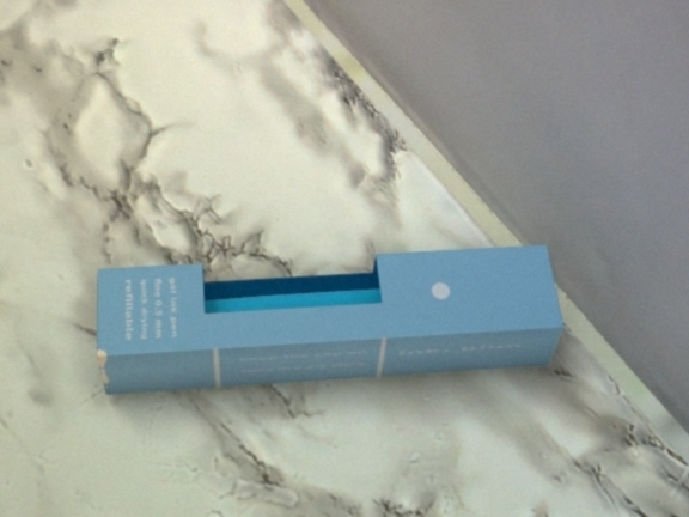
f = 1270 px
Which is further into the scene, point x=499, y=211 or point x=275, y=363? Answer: Point x=499, y=211, by depth.
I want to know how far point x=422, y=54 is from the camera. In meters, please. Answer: About 0.531 metres from the camera.
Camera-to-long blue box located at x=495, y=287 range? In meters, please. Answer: I'd estimate 0.462 metres.
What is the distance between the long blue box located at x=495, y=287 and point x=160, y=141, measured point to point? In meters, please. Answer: Roughly 0.158 metres.
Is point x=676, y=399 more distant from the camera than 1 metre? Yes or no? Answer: no
